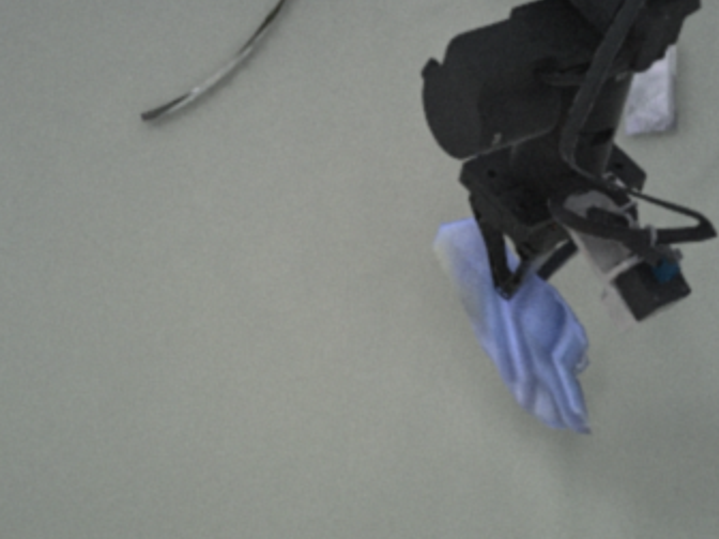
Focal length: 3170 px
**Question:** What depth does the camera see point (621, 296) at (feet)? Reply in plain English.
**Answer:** Seen from the camera, point (621, 296) lies at a depth of 6.2 feet.

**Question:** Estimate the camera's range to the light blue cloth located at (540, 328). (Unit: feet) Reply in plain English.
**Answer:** The camera depth at the light blue cloth located at (540, 328) is 6.4 feet.

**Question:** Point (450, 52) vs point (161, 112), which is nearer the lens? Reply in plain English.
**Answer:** Of point (450, 52) and point (161, 112), the one in front from the camera's view is point (450, 52).

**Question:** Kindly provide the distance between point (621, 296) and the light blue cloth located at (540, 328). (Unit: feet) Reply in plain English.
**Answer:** The Euclidean distance from point (621, 296) to the light blue cloth located at (540, 328) measures 0.3 feet.

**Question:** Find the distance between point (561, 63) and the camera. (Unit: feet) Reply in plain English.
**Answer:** The camera sees point (561, 63) at a depth of 5.9 feet.

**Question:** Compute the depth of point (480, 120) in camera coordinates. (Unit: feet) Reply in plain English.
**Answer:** The estimated depth of point (480, 120) from the camera is 5.9 feet.

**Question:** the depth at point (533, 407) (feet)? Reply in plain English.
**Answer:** The picture puts point (533, 407) at a depth of 6.6 feet.

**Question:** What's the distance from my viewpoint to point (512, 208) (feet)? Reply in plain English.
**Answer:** Point (512, 208) is at a depth of 6.2 feet.

